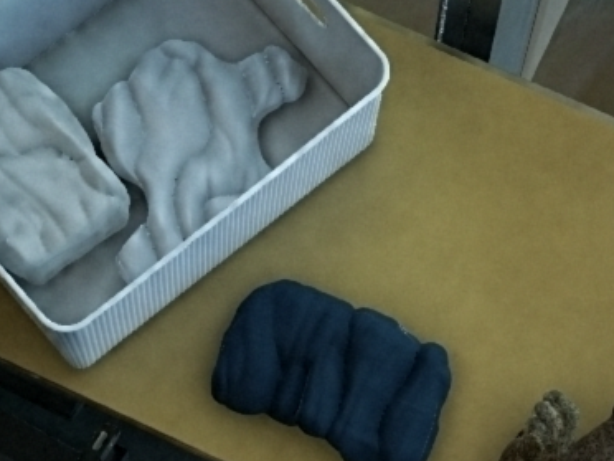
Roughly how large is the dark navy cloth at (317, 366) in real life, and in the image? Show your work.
True size ≈ 20.8 cm
Edge pixels: (229, 326), (438, 422)
Size in the image = √((438 − 229)² + (422 − 326)²) = 230 px
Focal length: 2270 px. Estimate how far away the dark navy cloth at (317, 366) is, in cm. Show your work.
Depth = focal length × true size / size in the image = 2270 × 20.8 / 230 = 205.3 cm
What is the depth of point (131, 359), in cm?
207.4
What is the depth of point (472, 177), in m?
2.126
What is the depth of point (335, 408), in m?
2.017
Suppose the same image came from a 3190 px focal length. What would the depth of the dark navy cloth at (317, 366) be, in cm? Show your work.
Depth = focal length × true size / size in the image = 3190 × 20.8 / 230 = 288.5 cm
